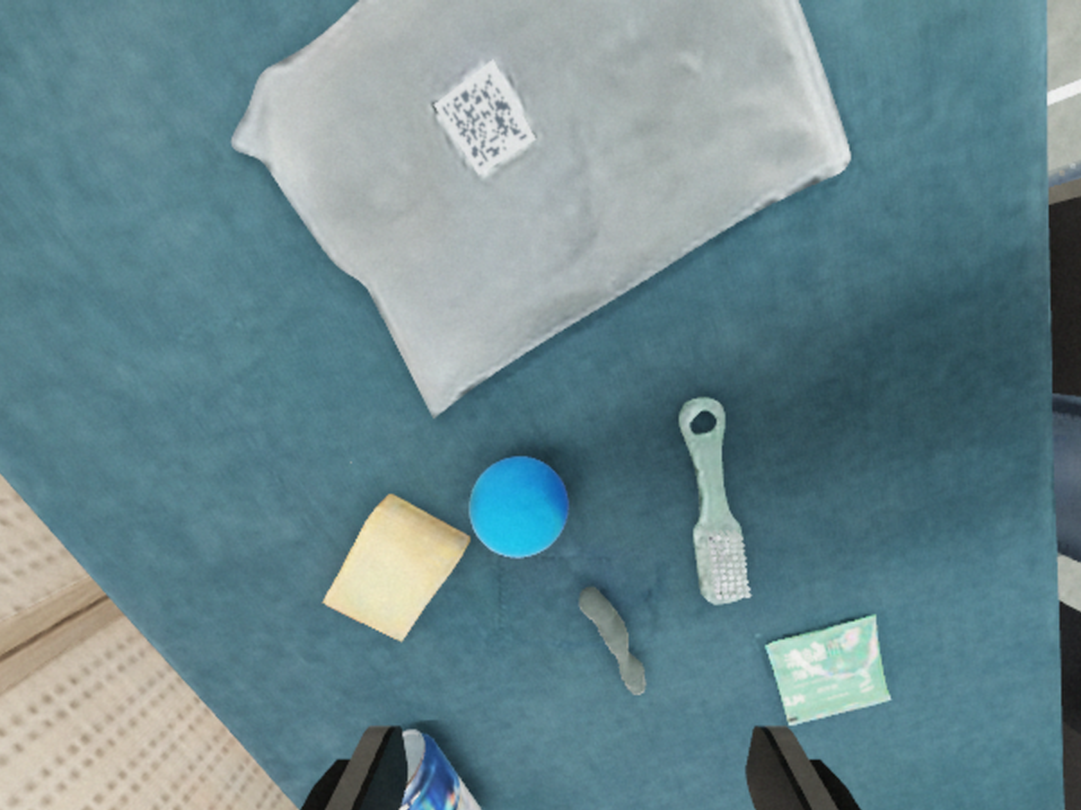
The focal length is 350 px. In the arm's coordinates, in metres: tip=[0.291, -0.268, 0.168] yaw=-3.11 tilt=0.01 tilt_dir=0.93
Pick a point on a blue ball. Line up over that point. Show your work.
Blue ball: pixel (512, 491)
Spot straight below the gripper: (568, 474)
Gap right in the image: about -0.033 m
Gap up in the image: about 0.012 m (as if seen from straight overhead; perspective puts the point's pixel below the landing spot)
Image right, in the arm's axes = (cos(yaw), sin(yaw)) = (cos(-3.11), sin(-3.11)) = (-1.000, -0.032)
Image up, in the arm's axes = (-sin(yaw), cos(yaw)) = (0.032, -1.000)
Move = gap right * image right + gap up * image up = -0.033 * (-1.000, -0.032) + 0.012 * (0.032, -1.000) = (0.033, -0.011) m
Goal = tip + move = (0.291, -0.268) + (0.033, -0.011) = (0.324, -0.279) m
Length of the move = sqrt(0.033^2 + (-0.011)^2) = 0.035 m
Lined up already (within 0.02 m)? 0.035 >= 0.02, so no
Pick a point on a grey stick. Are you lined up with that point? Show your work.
Grey stick: pixel (609, 616)
Spot straight below the gripper: (568, 474)
Gap right in the image: about 0.033 m
Gap up in the image: about -0.110 m
Image right, in the arm's axes = (cos(yaw), sin(yaw)) = (cos(-3.11), sin(-3.11)) = (-1.000, -0.032)
Image up, in the arm's axes = (-sin(yaw), cos(yaw)) = (0.032, -1.000)
Move = gap right * image right + gap up * image up = 0.033 * (-1.000, -0.032) + (-0.110) * (0.032, -1.000) = (-0.037, 0.109) m
Goal = tip + move = (0.291, -0.268) + (-0.037, 0.109) = (0.254, -0.159) m
Length of the move = sqrt((-0.037)^2 + 0.109^2) = 0.115 m
Lined up (within 0.02 m)? 0.115 >= 0.02, so no
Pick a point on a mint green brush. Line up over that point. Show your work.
Mint green brush: pixel (717, 588)
Spot straight below the gripper: (568, 474)
Gap right in the image: about 0.112 m
Gap up in the image: about -0.085 m
Image right, in the arm's axes = (cos(yaw), sin(yaw)) = (cos(-3.11), sin(-3.11)) = (-1.000, -0.032)
Image up, in the arm's axes = (-sin(yaw), cos(yaw)) = (0.032, -1.000)
Move = gap right * image right + gap up * image up = 0.112 * (-1.000, -0.032) + (-0.085) * (0.032, -1.000) = (-0.115, 0.081) m
Goal = tip + move = (0.291, -0.268) + (-0.115, 0.081) = (0.176, -0.187) m
Length of the move = sqrt((-0.115)^2 + 0.081^2) = 0.141 m
Lined up already (within 0.02 m)? 0.141 >= 0.02, so no
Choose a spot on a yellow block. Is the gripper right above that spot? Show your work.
Yellow block: pixel (394, 550)
Spot straight below the gripper: (568, 474)
Gap right in the image: about -0.122 m
Gap up in the image: about -0.048 m
Image right, in the arm's axes = (cos(yaw), sin(yaw)) = (cos(-3.11), sin(-3.11)) = (-1.000, -0.032)
Image up, in the arm's axes = (-sin(yaw), cos(yaw)) = (0.032, -1.000)
Move = gap right * image right + gap up * image up = -0.122 * (-1.000, -0.032) + (-0.048) * (0.032, -1.000) = (0.120, 0.052) m
Goal = tip + move = (0.291, -0.268) + (0.120, 0.052) = (0.411, -0.216) m
Length of the move = sqrt(0.120^2 + 0.052^2) = 0.131 m
Lined up (within 0.02 m)? 0.131 >= 0.02, so no
